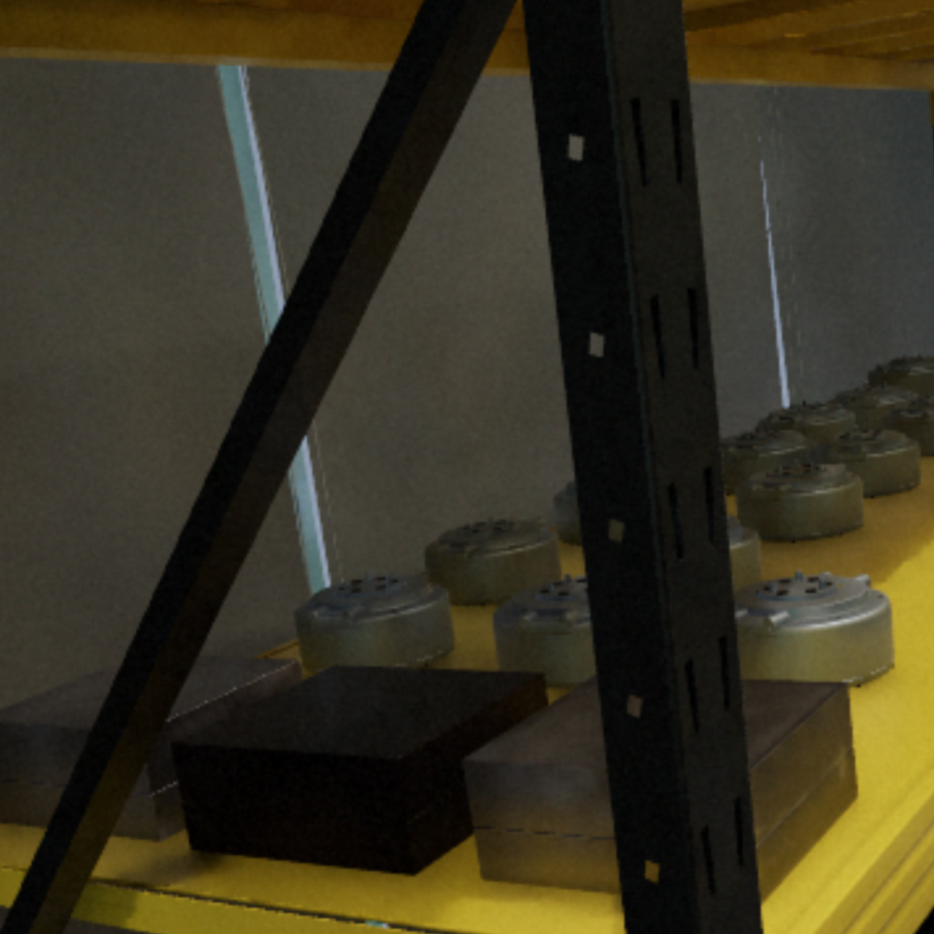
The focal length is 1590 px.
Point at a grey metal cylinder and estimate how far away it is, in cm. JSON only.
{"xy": [819, 494], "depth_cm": 115.8}
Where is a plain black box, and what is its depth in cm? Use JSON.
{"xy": [355, 788], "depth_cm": 63.7}
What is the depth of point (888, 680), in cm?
81.7
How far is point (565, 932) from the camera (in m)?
0.571
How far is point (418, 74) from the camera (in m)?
0.447
